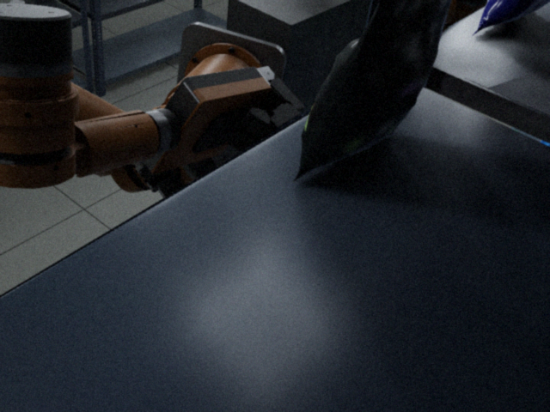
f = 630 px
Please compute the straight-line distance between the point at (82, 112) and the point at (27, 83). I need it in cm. About 35.2 centimetres.
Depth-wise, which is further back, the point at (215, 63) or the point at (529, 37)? That's the point at (215, 63).
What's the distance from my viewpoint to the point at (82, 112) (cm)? The depth is 83.4 centimetres.
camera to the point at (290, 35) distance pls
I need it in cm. 118.2 centimetres or so.
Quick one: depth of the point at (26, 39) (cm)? Roughly 47.5 centimetres from the viewpoint.
